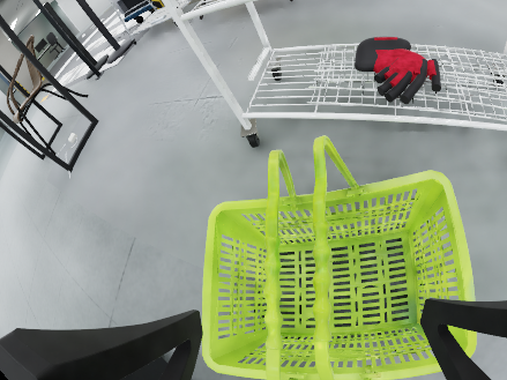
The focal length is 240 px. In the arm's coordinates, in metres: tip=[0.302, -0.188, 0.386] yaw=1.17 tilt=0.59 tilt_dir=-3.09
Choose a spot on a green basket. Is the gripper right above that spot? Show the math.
Green basket: pixel (220, 362)
Spot straight below the gripper: (348, 297)
Gap right in the image ~ -0.163 m
Gap up in the image ~ -0.091 m
Image right, in the arm's axes = (cos(yaw), sin(yaw)) = (cos(1.17), sin(1.17)) = (0.390, 0.921)
Image up, in the arm's axes = (-sin(yaw), cos(yaw)) = (-0.921, 0.390)
Move = gap right * image right + gap up * image up = -0.163 * (0.390, 0.921) + (-0.091) * (-0.921, 0.390) = (0.020, -0.186) m
New position = tip + move = (0.302, -0.188) + (0.020, -0.186) = (0.322, -0.374) m
Length of the move = sqrt(0.020**2 + (-0.186)**2) = 0.187 m
Lined up (within 0.02 m)? 0.187 >= 0.02, so no
